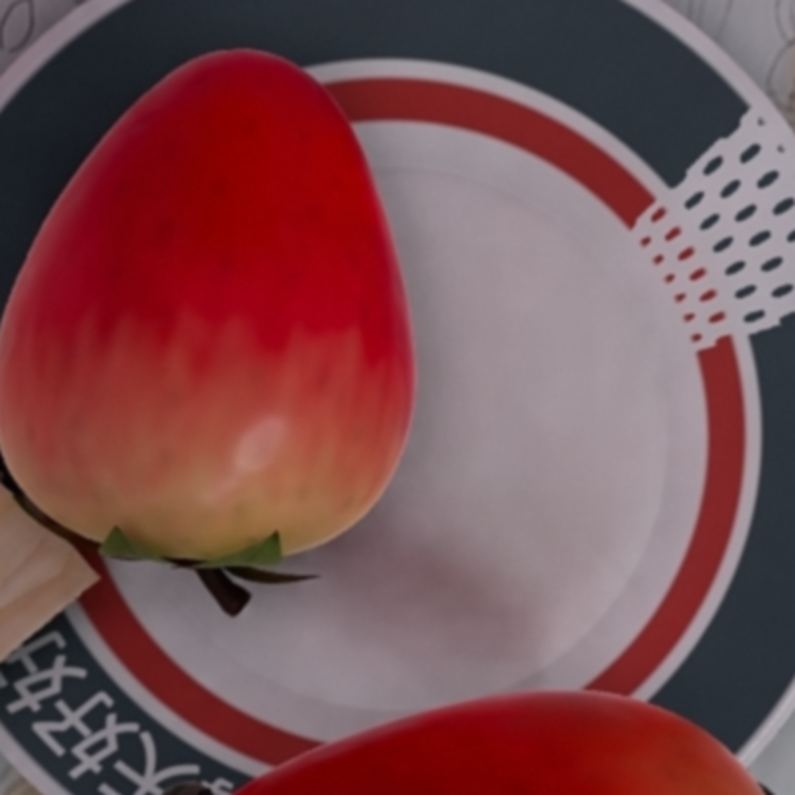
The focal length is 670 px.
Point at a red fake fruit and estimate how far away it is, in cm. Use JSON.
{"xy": [274, 413], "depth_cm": 8.3}
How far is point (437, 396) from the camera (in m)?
0.132
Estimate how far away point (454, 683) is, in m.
0.136
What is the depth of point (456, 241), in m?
0.129
